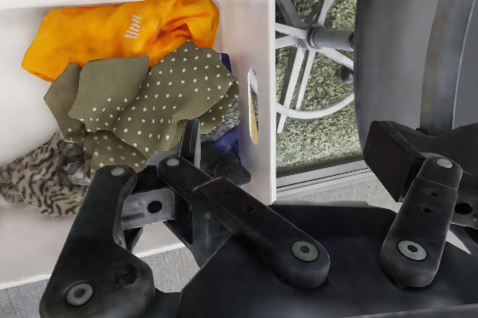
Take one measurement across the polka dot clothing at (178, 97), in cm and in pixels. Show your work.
Physical size ≈ 19.3 cm
Edge pixels: (74, 118), (238, 85)
Size in pixels = sqrt((238 - 74)^2 + (118 - 85)^2) = 167 px
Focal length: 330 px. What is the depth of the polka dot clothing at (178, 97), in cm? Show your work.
Distance = focal length * physical size / size in pixels = 330 * 19.3 / 167 = 38.1 cm
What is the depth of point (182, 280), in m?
1.48
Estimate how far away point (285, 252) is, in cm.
7.6
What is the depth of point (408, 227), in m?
0.08
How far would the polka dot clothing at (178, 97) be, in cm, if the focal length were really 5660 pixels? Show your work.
Distance = focal length * physical size / size in pixels = 5660 * 19.3 / 167 = 654.1 cm
